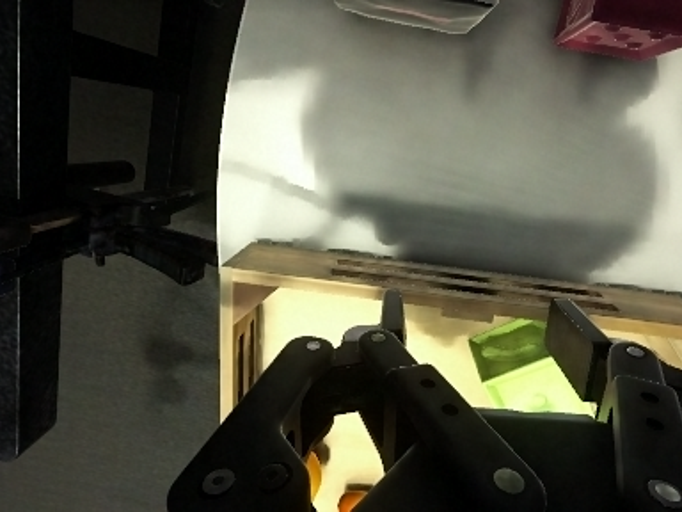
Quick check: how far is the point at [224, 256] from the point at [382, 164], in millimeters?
Around 132mm.
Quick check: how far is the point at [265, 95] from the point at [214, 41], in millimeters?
Around 837mm.
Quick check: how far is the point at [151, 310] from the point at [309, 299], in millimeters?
Around 1051mm.
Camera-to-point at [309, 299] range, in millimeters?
Approximately 293mm.
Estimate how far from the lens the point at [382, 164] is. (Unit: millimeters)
262mm, roughly.
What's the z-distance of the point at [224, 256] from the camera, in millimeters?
That's 297mm.
